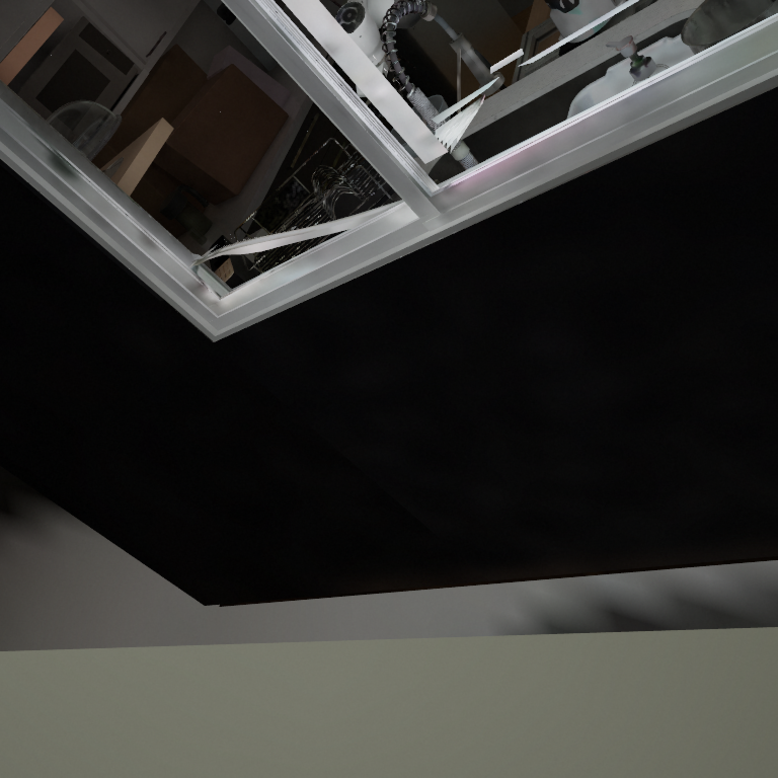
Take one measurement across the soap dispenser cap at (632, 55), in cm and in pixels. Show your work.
Real size: about 7.4 cm
Edge pixels: (620, 41), (649, 76)
Apparent size = sqrt((649 - 620)^2 + (76 - 41)^2) = 45 px
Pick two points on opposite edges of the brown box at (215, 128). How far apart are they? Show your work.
Real size: about 33.6 cm
Edge pixels: (185, 107), (260, 160)
Apparent size = sqrt((260 - 185)^2 + (160 - 107)^2) = 92 px
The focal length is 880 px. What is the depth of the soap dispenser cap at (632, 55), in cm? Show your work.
Distance from the camera = focal length * real size / apparent size = 880 * 7.4 / 45 = 144.7 cm
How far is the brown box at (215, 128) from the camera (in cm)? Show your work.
Distance from the camera = focal length * real size / apparent size = 880 * 33.6 / 92 = 321.4 cm
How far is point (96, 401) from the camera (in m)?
2.412
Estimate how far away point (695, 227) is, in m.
1.320
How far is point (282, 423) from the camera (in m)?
2.169
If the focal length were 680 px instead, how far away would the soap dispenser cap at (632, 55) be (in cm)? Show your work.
Distance from the camera = focal length * real size / apparent size = 680 * 7.4 / 45 = 111.8 cm
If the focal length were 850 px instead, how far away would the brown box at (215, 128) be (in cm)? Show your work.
Distance from the camera = focal length * real size / apparent size = 850 * 33.6 / 92 = 310.4 cm
